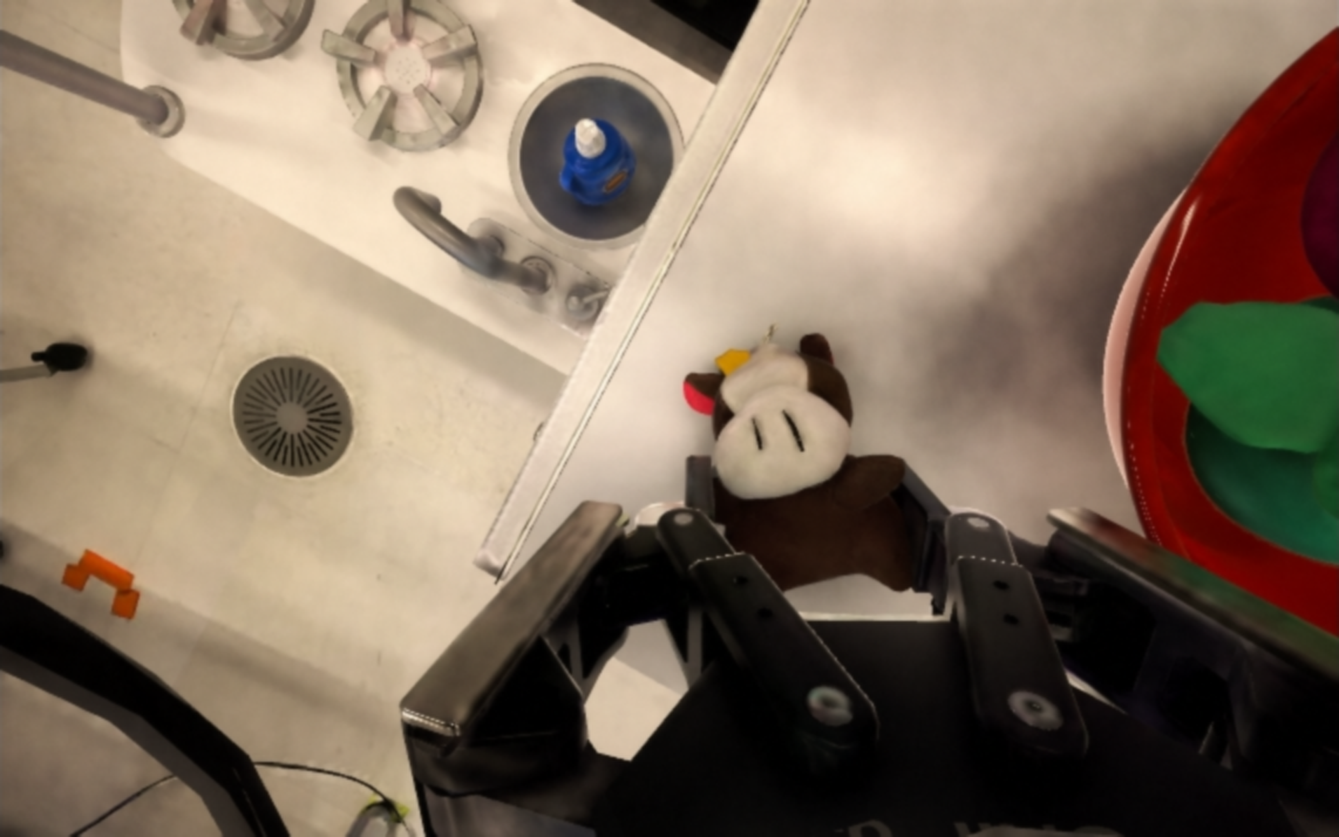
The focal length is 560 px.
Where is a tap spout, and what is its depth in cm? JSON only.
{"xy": [448, 241], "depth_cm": 38.0}
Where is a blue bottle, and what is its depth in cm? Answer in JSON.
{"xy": [591, 173], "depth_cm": 49.3}
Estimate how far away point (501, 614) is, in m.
0.09
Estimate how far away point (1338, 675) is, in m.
0.07
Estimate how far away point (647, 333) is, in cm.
16.9
